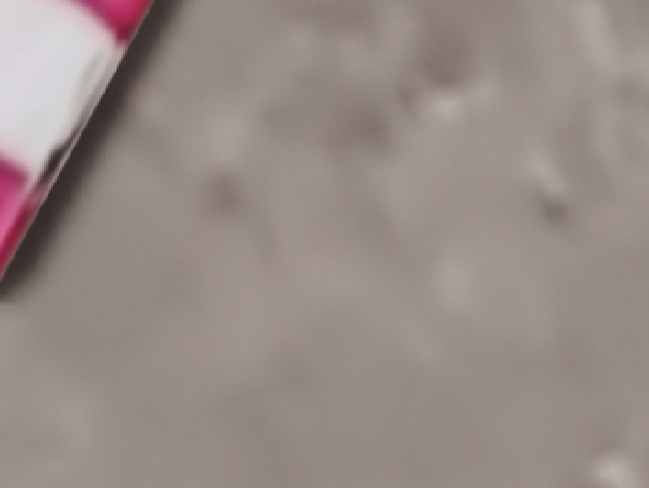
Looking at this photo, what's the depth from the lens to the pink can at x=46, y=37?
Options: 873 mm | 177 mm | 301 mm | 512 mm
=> 301 mm
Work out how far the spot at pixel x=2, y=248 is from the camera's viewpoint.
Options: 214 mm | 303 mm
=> 303 mm
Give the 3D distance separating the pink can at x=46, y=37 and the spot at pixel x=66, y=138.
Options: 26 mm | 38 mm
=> 26 mm
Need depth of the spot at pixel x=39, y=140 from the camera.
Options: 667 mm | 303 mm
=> 303 mm
